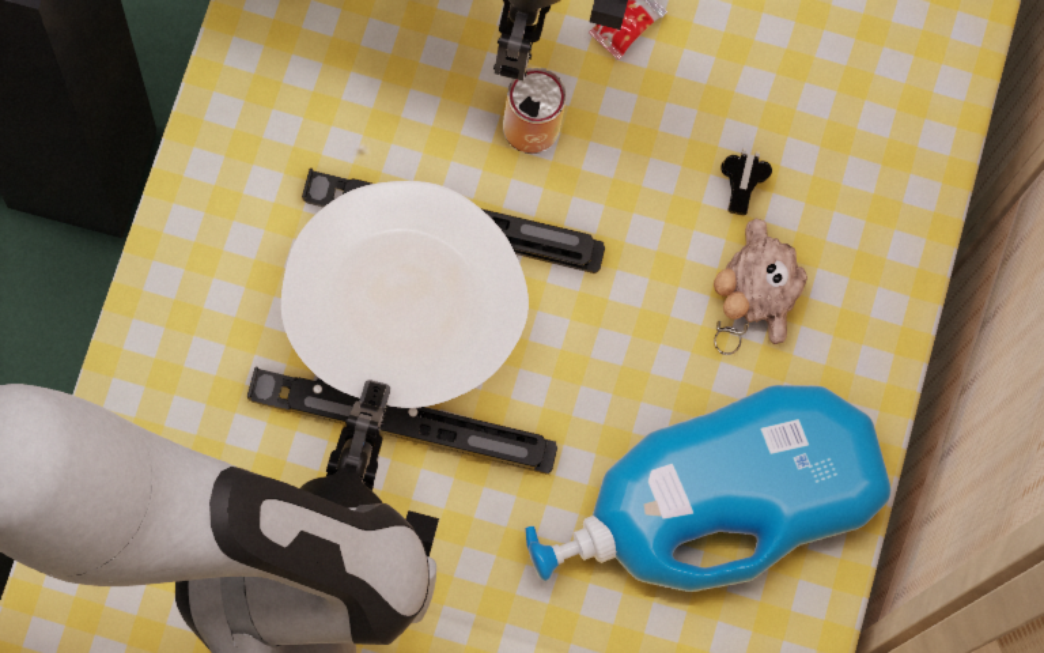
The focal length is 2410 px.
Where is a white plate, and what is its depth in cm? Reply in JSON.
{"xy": [371, 278], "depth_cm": 205.1}
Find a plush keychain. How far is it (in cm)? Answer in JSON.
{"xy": [770, 271], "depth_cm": 207.2}
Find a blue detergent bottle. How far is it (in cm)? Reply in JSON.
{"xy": [787, 450], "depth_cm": 202.0}
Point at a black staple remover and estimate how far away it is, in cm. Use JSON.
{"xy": [755, 173], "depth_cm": 211.5}
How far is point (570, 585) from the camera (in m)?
2.05
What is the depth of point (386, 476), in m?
2.06
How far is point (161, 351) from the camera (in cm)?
207.8
